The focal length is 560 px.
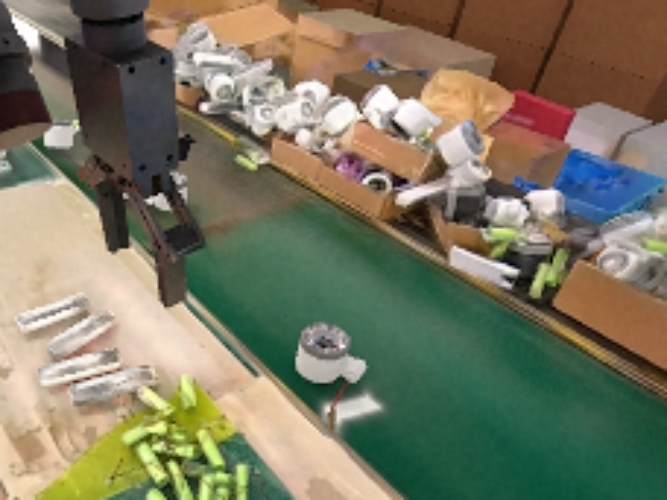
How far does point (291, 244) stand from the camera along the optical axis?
967mm

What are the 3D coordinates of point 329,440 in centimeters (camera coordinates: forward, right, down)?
(61.8, -1.1, 21.1)

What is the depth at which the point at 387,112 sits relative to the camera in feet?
3.734

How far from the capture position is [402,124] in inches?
42.43

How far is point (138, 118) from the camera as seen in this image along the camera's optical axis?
36.4cm

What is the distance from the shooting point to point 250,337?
0.747m

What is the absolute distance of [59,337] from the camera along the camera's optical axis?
0.641 m

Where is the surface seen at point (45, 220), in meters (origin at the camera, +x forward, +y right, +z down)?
(0.876, -0.490, -0.053)

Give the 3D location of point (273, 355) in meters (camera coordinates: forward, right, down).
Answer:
(0.728, -0.085, 0.139)

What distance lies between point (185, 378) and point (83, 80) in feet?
1.190

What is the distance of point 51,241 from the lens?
2.724 ft

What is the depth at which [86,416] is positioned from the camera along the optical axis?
562mm

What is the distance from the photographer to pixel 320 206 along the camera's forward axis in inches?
43.24
